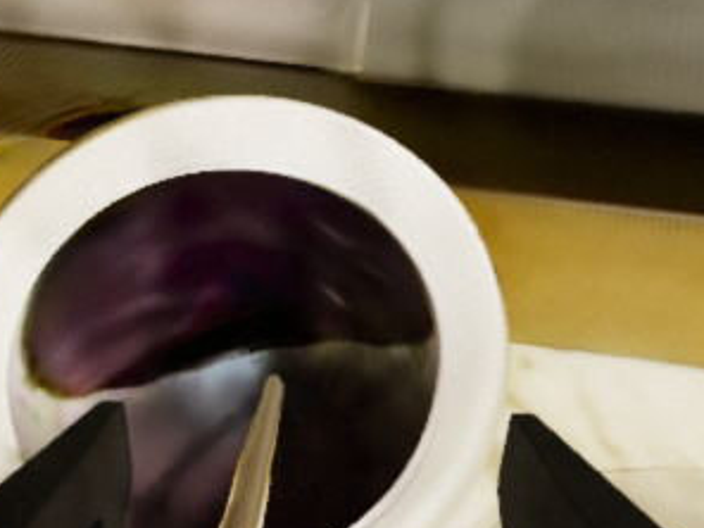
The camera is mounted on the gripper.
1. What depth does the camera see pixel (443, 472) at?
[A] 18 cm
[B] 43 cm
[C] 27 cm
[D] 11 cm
[A] 18 cm
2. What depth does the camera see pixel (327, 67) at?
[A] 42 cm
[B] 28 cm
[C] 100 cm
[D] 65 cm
[B] 28 cm
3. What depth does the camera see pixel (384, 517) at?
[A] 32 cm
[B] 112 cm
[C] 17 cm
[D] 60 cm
[C] 17 cm
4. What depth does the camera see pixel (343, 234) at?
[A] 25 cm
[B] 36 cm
[A] 25 cm
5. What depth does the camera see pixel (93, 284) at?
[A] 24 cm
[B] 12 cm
[A] 24 cm
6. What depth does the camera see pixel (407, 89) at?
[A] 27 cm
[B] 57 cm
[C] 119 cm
[A] 27 cm
